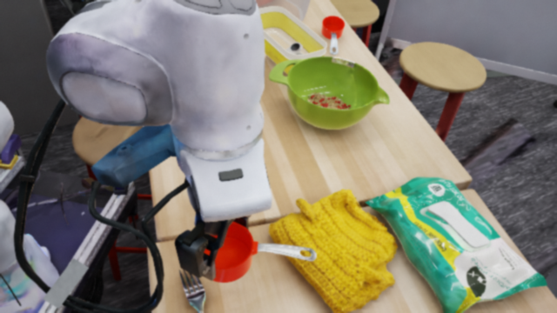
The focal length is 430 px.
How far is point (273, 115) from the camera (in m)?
0.922
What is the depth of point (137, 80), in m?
0.323
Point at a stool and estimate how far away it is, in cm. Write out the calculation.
Location: (445, 58)
Edge pixels: (399, 60), (461, 101)
Size in pixels = sqrt((461 - 399)**2 + (101 - 60)**2) = 74 px
Physical size ~ 29.2 cm
Distance = focal length * physical size / size in pixels = 430 * 29.2 / 74 = 169.7 cm
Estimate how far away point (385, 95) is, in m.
0.867
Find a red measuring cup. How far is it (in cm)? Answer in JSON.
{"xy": [235, 243], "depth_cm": 58.6}
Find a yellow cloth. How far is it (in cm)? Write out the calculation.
Location: (353, 277)
Edge pixels: (299, 198), (380, 293)
Size in pixels = sqrt((380 - 299)**2 + (293 - 198)**2) = 125 px
Physical size ~ 18.4 cm
Distance = focal length * physical size / size in pixels = 430 * 18.4 / 125 = 63.3 cm
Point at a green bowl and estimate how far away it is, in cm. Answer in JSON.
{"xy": [320, 76], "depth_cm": 96.2}
